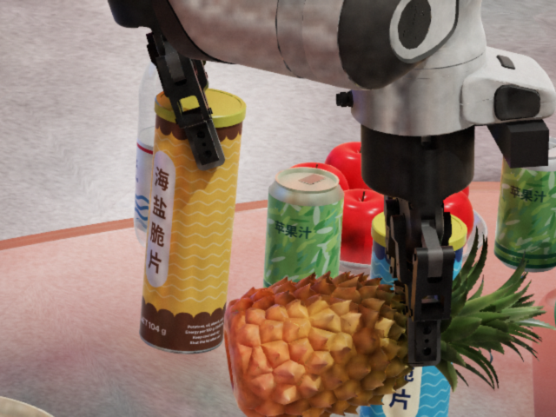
### Depth of the spot at (x=431, y=248) from the viewer? [m]
1.53

### Find the distance between the pineapple at (x=342, y=360) and the camera. [m]
1.57

### Which has the larger distance to the camera, the spot at (x=125, y=87) or the spot at (x=353, y=397)?
spot at (x=125, y=87)

### Camera-to-spot at (x=88, y=117) range? [m]
3.62

### How far is the spot at (x=491, y=170) from me, looking through this camera? [m]
3.48

### Give the depth of the spot at (x=16, y=77) relative to the camera. [m]
3.77

### How far is the spot at (x=353, y=397) away from the pineapple at (x=342, y=360)? [m]
0.03

### What distance is the spot at (x=326, y=367) from the camera at? [m]
1.57

